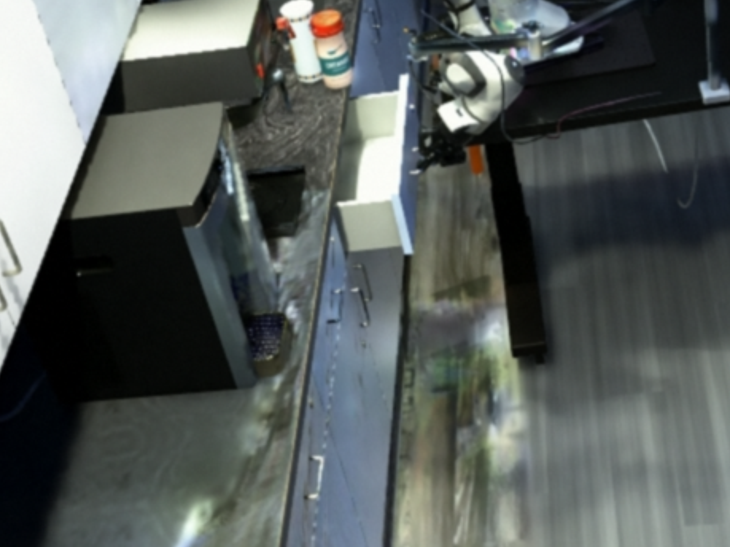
Q: Which is farther from the spot the photo was taken from, the surface at x=169, y=3 or the surface at x=683, y=183? Answer in JSON.
A: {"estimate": "surface at x=683, y=183"}
Q: Which is farther from the spot the photo was taken from, the surface at x=205, y=318 or the surface at x=673, y=345? Answer in JSON.
A: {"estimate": "surface at x=673, y=345"}
Q: Which is farther from the spot the photo was taken from, the surface at x=13, y=290 or the surface at x=59, y=342? Answer in JSON.
A: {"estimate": "surface at x=59, y=342"}
Q: Quick sanity check: the surface at x=53, y=310 more than 6m out from the camera? Answer in JSON.
A: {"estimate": false}
